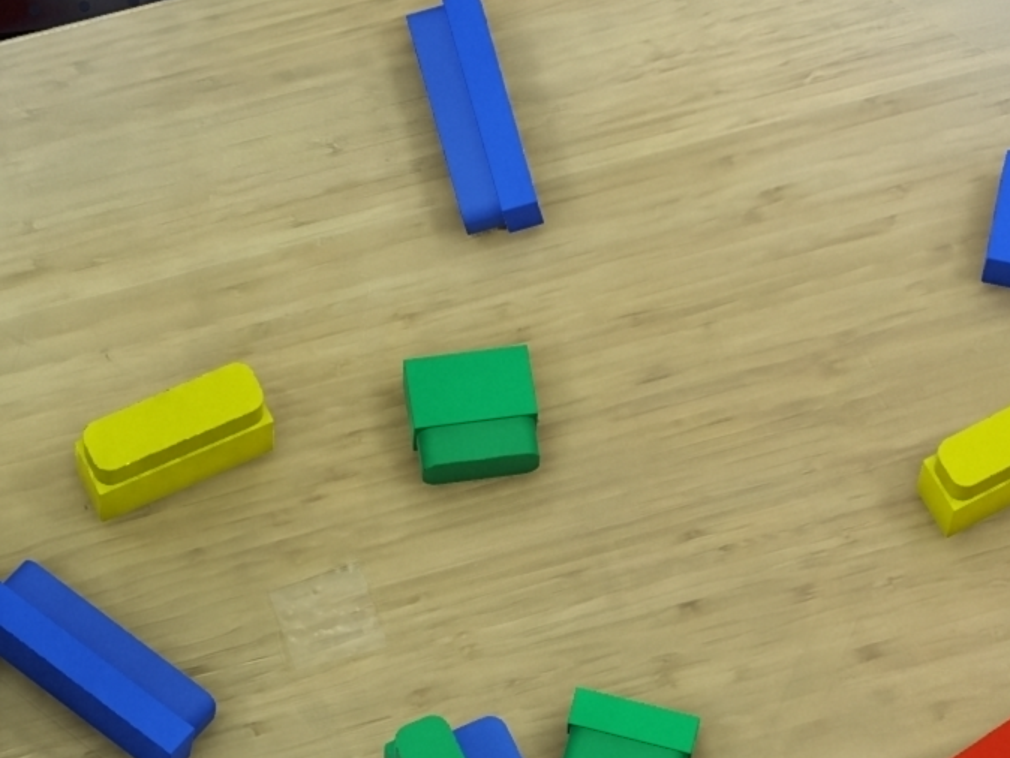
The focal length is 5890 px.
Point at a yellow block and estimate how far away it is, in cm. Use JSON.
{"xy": [982, 460], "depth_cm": 295.0}
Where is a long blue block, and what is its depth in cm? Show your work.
Location: (44, 629)
Edge pixels: (66, 706), (125, 629)
Span in pixels = √((125 - 66)² + (706 - 629)²) = 97 px
Real span ≈ 4.9 cm
Depth = focal length · real span / span in pixels = 5890 · 4.9 / 97 = 297.5 cm
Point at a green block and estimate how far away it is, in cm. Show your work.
Location: (480, 427)
Edge pixels: (409, 423), (537, 407)
Span in pixels = √((537 - 409)² + (423 - 407)²) = 129 px
Real span ≈ 6.5 cm
Depth = focal length · real span / span in pixels = 5890 · 6.5 / 129 = 296.8 cm
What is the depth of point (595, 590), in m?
2.971
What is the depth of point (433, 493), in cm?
298.5
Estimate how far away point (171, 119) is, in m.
3.053
